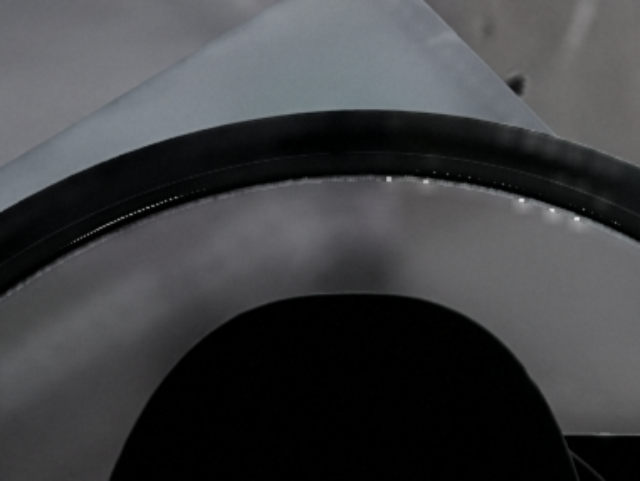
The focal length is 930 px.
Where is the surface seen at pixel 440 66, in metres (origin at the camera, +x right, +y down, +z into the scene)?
(0.062, -0.089, 0.479)

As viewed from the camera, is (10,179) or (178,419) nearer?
(178,419)

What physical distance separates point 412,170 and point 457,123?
0.053 ft

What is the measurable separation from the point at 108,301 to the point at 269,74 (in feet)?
1.074

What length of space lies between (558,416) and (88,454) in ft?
0.253

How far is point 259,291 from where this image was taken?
6.64 inches

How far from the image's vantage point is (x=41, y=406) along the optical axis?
0.163m

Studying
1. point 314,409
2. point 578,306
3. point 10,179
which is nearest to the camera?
point 314,409

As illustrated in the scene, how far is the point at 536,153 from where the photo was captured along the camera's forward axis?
183mm

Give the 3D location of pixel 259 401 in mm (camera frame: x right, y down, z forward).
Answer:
(-7, 19, 111)

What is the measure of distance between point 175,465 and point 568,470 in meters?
0.045

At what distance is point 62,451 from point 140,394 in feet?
0.049

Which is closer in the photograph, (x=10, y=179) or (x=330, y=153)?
(x=330, y=153)

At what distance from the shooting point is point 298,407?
11.0cm

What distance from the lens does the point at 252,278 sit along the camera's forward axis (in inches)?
6.70

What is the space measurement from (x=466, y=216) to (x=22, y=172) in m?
0.342

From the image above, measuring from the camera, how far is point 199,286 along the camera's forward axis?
0.171 m

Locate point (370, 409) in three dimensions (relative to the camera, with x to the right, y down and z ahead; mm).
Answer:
(6, 20, 109)

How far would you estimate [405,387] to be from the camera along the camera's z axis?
0.110 metres

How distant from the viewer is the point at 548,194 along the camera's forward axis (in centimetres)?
17.6

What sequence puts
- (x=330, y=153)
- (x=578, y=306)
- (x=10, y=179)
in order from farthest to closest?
1. (x=10, y=179)
2. (x=330, y=153)
3. (x=578, y=306)

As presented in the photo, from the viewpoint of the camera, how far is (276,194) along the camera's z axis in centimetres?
18.0

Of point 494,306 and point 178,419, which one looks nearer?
point 178,419
